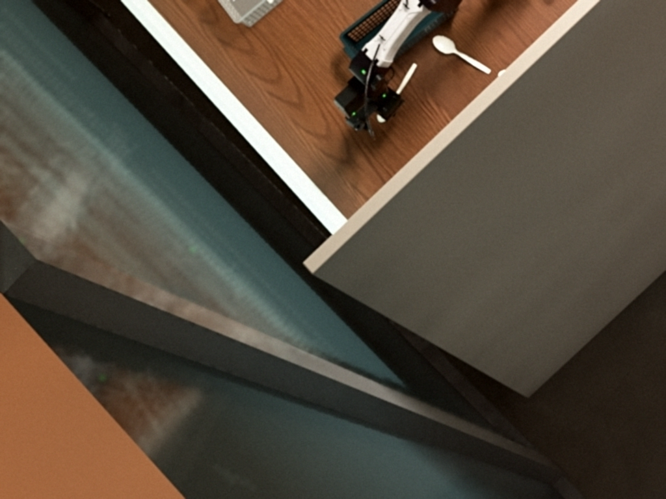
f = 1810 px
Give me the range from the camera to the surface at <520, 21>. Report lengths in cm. I'd say 445 centimetres.
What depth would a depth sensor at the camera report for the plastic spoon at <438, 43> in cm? It's about 449 centimetres away.
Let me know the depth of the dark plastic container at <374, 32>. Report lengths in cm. Its depth is about 455 centimetres.
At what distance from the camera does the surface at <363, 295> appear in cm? I'd estimate 338 centimetres.
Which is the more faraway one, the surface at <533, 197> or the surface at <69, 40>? The surface at <69, 40>, by depth.
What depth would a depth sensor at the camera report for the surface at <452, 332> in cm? 398 centimetres or so.
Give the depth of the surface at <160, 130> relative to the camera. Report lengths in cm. Looks like 446 centimetres.
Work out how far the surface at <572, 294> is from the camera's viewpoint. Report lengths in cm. Around 447 centimetres.
